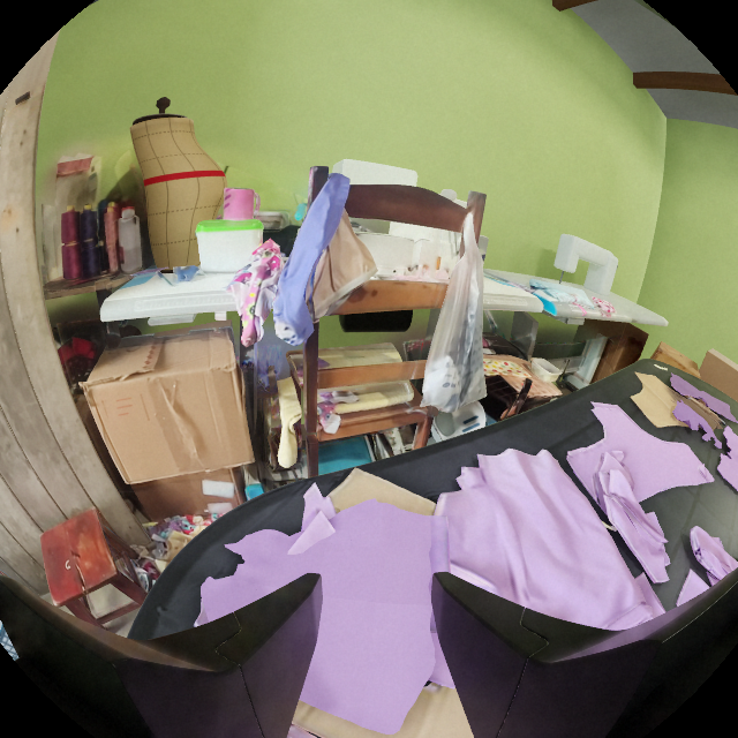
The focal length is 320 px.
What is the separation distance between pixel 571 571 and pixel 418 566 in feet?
0.399

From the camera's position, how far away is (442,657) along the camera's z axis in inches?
4.94

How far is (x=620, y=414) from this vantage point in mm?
388

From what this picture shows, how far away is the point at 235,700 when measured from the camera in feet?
0.078

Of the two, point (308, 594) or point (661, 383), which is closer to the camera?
point (308, 594)

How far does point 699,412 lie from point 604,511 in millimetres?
506

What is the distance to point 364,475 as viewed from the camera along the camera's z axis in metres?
0.242

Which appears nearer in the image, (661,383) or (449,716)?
(449,716)

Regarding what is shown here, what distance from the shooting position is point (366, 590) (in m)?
0.152

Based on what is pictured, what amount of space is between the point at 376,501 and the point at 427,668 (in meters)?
0.126

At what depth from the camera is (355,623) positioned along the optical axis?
5.32 inches

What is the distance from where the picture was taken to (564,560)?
0.175 meters

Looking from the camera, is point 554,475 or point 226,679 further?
point 554,475

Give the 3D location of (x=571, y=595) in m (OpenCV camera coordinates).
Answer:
(0.141, 0.157, 0.148)

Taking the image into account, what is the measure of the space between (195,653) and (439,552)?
7.45 inches

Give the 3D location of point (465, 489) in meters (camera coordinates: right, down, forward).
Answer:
(0.082, 0.103, 0.249)

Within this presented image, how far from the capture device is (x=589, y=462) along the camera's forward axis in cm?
29.6

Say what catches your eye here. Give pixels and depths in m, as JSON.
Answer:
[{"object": "flat purple cut panel", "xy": [648, 461], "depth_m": 0.299}, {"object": "small red stool", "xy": [76, 570], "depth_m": 0.387}, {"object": "crumpled purple offcut", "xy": [616, 487], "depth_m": 0.239}, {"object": "ragged purple scrap", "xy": [683, 415], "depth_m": 0.380}]
